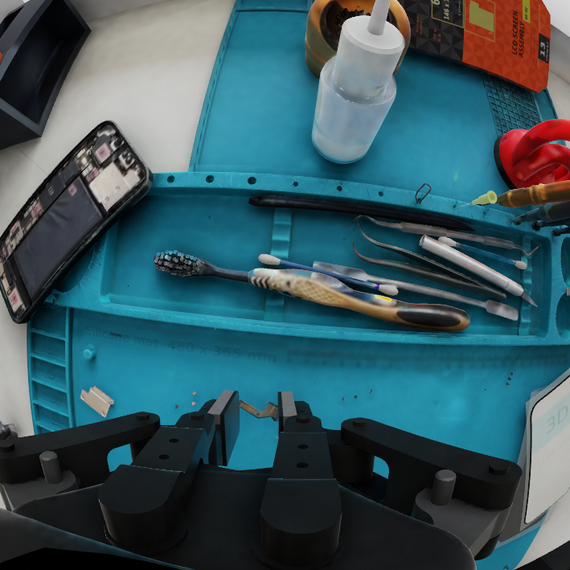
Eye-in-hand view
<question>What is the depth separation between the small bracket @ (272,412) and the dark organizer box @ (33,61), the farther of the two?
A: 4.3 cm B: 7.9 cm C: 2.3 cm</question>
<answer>C</answer>
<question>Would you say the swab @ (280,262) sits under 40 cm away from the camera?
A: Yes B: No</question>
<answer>A</answer>
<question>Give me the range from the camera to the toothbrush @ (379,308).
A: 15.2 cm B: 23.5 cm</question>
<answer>A</answer>
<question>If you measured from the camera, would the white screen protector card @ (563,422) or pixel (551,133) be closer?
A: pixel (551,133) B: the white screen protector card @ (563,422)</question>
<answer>A</answer>
